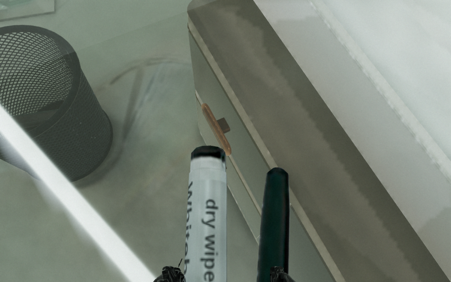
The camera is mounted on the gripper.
does the gripper's pointing line pass within 5 cm of the white marker at pixel (211, 162)
Answer yes or no.
Answer:
Yes.
If the end effector should aim straight at point (414, 61), what in-plane move is needed (centimetres)? Use a full sentence.
Answer:
For the TCP to aim directly at point (414, 61), the required in-plane correction is 4.5 cm right and 6.1 cm up.
In this camera frame, is point (355, 11) above or below where the gripper is pointing, i.e. should it move up or down? Use a full sentence.
Answer:
To face point (355, 11) head-on, the arm should shift in its camera frame up.
